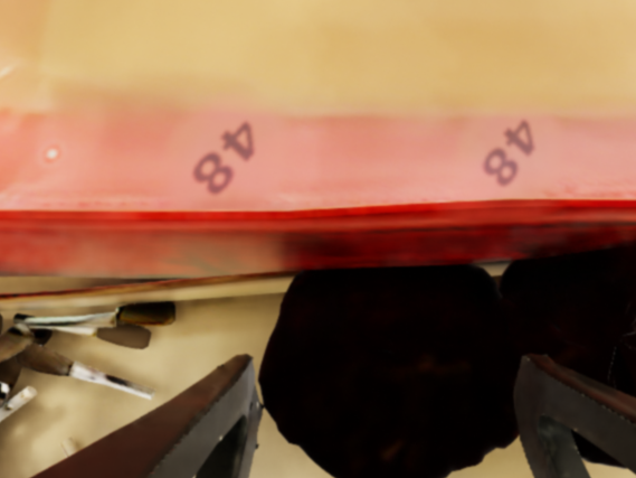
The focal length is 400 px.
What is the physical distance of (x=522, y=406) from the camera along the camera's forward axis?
0.269 ft

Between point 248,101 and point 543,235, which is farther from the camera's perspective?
point 248,101

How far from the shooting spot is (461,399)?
92mm

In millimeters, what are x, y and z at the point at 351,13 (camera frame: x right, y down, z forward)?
(10, -59, 124)

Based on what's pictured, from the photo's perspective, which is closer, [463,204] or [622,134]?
[463,204]

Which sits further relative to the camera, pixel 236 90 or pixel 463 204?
pixel 236 90

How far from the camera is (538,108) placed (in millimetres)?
112

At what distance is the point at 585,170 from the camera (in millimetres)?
104

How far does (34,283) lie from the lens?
0.154 metres

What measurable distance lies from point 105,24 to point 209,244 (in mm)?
84

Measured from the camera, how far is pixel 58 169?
0.106m

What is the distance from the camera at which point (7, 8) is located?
12.5 centimetres

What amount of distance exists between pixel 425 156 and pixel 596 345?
66 mm

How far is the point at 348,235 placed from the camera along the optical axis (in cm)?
7.0

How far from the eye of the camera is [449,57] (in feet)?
0.387

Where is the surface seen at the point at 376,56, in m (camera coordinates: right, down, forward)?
(0.017, -0.047, 0.118)

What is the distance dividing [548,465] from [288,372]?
0.061 m

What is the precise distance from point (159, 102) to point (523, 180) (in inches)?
3.75

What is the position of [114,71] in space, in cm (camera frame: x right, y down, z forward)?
(-5.2, -4.1, 11.7)

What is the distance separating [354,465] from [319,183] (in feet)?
0.230

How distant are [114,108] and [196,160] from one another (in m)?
0.026
